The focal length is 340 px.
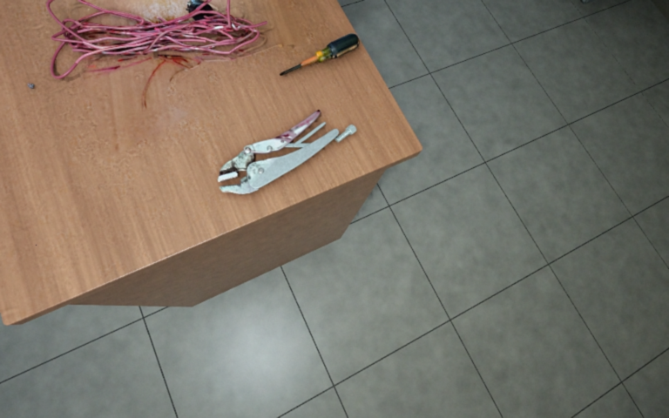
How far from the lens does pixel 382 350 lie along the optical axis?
1150 mm

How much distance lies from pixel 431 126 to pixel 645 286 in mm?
1036

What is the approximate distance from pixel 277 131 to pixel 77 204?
0.286 meters

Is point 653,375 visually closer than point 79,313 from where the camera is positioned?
No

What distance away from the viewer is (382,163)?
0.523m

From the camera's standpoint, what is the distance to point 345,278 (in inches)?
47.37

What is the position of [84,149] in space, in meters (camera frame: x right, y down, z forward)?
(-0.349, -0.083, 0.477)

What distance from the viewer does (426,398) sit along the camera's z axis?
1.123 m

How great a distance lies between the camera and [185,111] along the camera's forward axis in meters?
0.510

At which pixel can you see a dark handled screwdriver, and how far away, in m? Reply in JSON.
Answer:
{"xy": [348, 41], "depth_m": 0.549}

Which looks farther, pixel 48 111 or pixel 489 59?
pixel 489 59

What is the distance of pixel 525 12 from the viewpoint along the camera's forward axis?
166.2cm

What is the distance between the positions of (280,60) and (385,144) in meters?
0.220

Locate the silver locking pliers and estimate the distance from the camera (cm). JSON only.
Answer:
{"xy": [243, 160], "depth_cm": 48.7}

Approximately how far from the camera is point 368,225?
126.7 centimetres

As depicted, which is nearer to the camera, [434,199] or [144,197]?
[144,197]

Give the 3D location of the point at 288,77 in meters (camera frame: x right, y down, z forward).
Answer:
(-0.073, -0.212, 0.547)

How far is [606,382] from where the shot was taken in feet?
3.952

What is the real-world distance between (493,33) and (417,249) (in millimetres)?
1120
